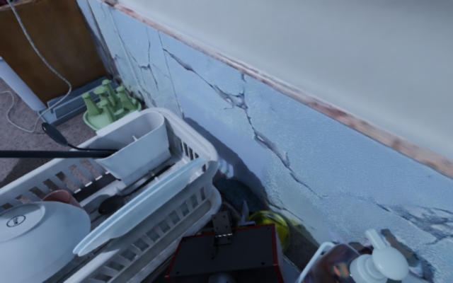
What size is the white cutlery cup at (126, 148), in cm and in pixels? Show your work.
True size ≈ 13.5 cm
Opposite edges: (101, 165), (164, 123)
Apparent size = √((164 − 101)² + (165 − 123)²) = 76 px
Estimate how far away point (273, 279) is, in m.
0.28
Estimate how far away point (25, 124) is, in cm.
70.4
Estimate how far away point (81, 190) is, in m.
0.44
